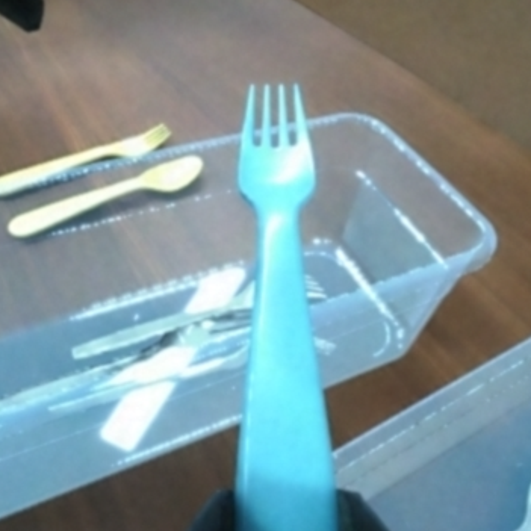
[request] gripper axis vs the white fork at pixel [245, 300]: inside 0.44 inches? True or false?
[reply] false
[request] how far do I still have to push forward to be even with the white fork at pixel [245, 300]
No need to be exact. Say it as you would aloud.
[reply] eight inches
